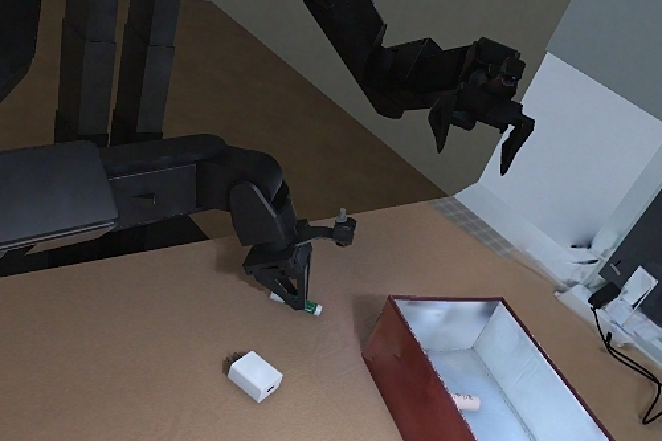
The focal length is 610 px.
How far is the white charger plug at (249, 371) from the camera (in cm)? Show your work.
Actual span ≈ 5.4 cm
Opposite edges: (236, 361), (273, 391)
Apparent span = sqrt((273 - 236)^2 + (391 - 361)^2) = 48 px
Depth = focal length * actual span / apparent span = 610 * 5.4 / 48 = 68.6 cm
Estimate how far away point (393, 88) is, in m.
1.12
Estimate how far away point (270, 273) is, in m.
0.75
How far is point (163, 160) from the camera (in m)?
0.64
